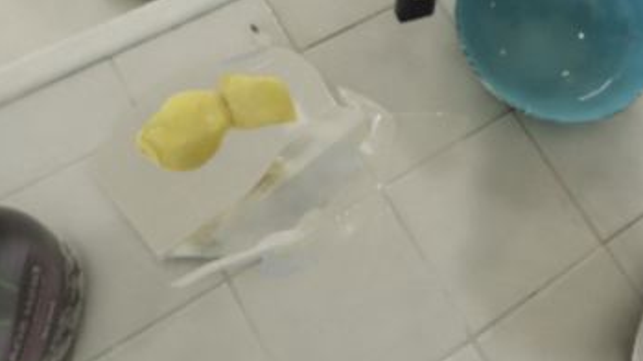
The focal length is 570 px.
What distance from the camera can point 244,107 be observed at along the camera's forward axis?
359 millimetres

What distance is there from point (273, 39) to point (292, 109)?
0.060 metres

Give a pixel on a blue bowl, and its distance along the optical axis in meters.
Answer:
(537, 26), 0.398 meters

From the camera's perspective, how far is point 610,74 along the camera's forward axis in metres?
0.376

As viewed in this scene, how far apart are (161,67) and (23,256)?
0.153 m

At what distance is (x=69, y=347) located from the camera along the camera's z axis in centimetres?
36.4

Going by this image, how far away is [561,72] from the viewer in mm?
390

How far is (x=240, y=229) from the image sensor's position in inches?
14.44

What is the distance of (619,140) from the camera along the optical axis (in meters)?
0.387

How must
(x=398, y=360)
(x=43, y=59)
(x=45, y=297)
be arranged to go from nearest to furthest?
(x=45, y=297), (x=398, y=360), (x=43, y=59)

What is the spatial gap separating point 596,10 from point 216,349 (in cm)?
34.6

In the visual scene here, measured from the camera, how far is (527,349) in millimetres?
360

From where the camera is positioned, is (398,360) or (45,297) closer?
(45,297)

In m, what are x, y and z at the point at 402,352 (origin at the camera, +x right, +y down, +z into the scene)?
(0.052, 0.105, 0.361)

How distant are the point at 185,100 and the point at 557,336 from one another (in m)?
0.278

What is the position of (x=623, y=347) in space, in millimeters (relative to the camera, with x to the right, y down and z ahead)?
(198, 109, 360)

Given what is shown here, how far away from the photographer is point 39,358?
1.078 ft
